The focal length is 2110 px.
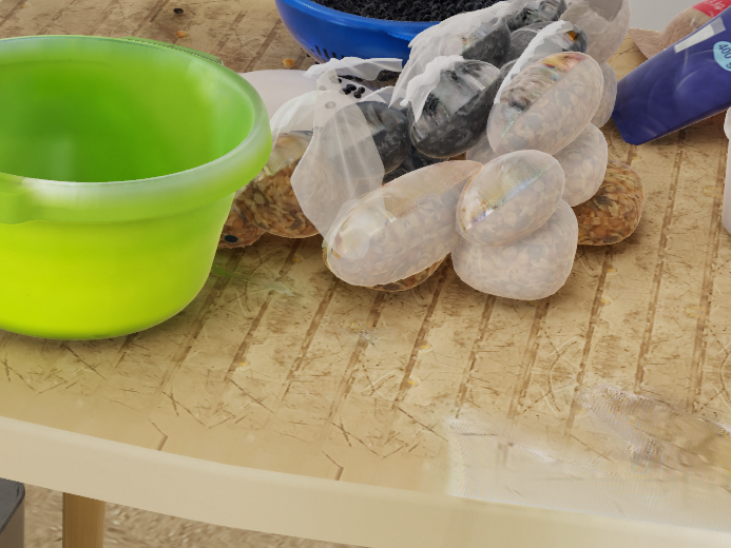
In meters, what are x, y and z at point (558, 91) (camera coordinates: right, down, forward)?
(0.138, -0.131, 1.501)

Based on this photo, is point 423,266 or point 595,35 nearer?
point 423,266

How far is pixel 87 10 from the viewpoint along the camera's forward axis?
1898 mm

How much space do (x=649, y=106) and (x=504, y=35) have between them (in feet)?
0.670

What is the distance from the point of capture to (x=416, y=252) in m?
1.442

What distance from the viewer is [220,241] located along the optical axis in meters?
1.526

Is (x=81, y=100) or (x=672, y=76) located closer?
(x=81, y=100)

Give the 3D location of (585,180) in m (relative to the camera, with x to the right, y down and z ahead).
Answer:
(0.160, -0.068, 1.527)

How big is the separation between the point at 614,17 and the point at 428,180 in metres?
0.311

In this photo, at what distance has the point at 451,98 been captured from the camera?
151.2 cm

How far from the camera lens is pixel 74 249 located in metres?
1.344

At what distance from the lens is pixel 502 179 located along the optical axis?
1.436 m

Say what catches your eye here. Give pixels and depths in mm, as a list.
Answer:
- green plastic tub [14,221]: 1302 mm

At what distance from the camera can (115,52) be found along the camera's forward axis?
59.99 inches

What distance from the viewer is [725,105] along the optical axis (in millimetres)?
1725

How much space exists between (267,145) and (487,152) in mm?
198

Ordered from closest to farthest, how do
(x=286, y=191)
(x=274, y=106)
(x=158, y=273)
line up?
(x=158, y=273), (x=286, y=191), (x=274, y=106)

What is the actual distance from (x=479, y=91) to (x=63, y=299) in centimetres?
34.8
